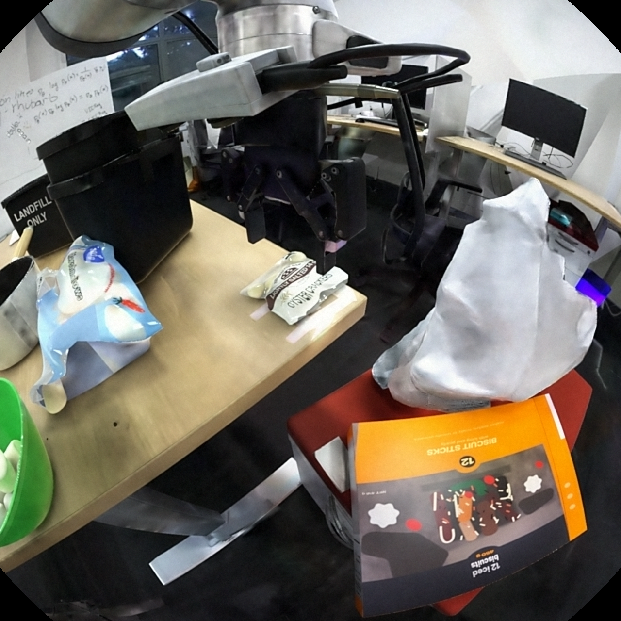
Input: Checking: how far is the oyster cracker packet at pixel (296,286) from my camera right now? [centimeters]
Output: The depth is 28.2 centimeters.
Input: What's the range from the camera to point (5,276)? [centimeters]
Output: Close to 25.0 centimeters.
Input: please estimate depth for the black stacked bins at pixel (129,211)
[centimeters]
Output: Looks like 25.4 centimeters.
